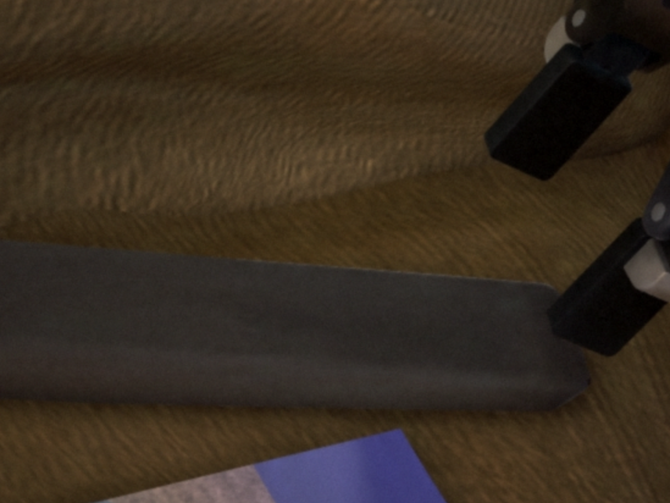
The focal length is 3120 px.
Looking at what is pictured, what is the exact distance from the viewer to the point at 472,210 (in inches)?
36.03

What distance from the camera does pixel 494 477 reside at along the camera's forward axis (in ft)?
2.704

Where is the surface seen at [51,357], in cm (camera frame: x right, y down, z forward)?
(-7.2, 2.7, 79.6)

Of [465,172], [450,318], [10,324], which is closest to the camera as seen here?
[10,324]

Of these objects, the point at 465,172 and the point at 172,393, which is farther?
the point at 465,172

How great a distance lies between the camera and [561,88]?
31.76 inches

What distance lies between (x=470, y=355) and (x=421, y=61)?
9.1cm

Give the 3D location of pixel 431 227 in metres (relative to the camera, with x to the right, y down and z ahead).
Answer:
(0.028, -0.007, 0.905)

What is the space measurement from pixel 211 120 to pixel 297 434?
4.75 inches

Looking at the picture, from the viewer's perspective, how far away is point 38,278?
0.808 m

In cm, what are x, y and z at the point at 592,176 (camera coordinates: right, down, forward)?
(7.9, -2.3, 95.7)

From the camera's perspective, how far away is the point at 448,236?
90.0 centimetres

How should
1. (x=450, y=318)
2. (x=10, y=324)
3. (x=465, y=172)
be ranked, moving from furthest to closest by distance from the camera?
(x=465, y=172) → (x=450, y=318) → (x=10, y=324)

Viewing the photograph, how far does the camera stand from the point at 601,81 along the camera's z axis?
2.651ft

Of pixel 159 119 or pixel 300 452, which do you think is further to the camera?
pixel 159 119

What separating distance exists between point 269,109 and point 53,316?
13.5 cm

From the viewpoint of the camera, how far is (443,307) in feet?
2.784

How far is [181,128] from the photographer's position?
2.945 ft

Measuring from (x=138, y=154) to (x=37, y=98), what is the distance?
45mm

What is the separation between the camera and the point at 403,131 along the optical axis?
0.925 m

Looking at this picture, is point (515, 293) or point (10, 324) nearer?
point (10, 324)

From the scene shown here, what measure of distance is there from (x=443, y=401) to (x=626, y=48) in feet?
0.353

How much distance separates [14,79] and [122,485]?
0.119 meters
